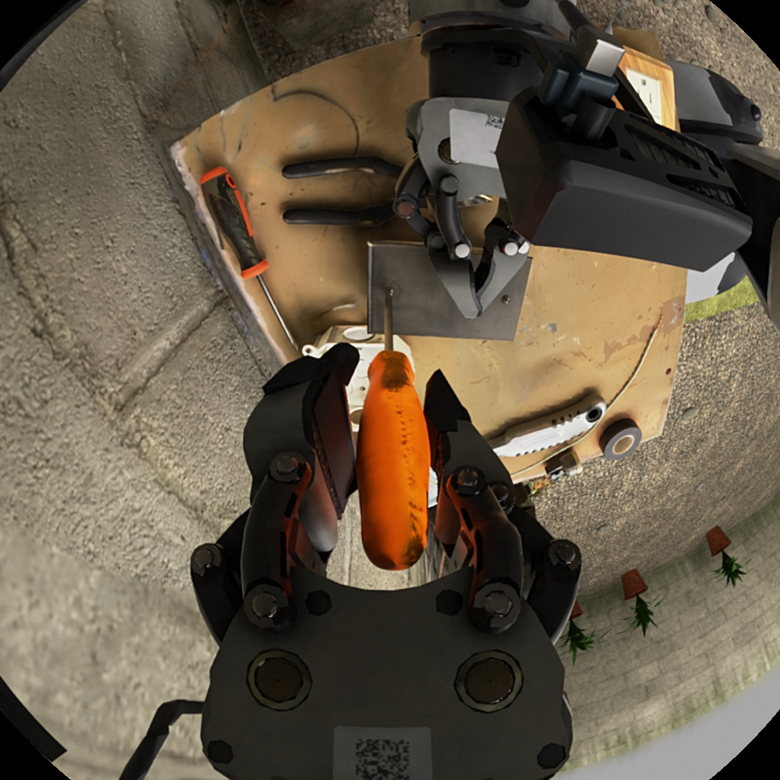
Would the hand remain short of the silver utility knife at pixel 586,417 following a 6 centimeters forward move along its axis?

yes

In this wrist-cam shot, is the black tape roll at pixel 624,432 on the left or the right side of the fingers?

The answer is right.

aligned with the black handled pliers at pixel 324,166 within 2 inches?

no

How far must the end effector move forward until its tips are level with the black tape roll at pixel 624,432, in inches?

I'd say 4.9 inches.

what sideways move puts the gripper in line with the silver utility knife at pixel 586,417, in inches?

Best guess: 8.4 inches right.

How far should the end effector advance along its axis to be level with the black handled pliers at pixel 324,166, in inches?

6.0 inches along the approach axis.

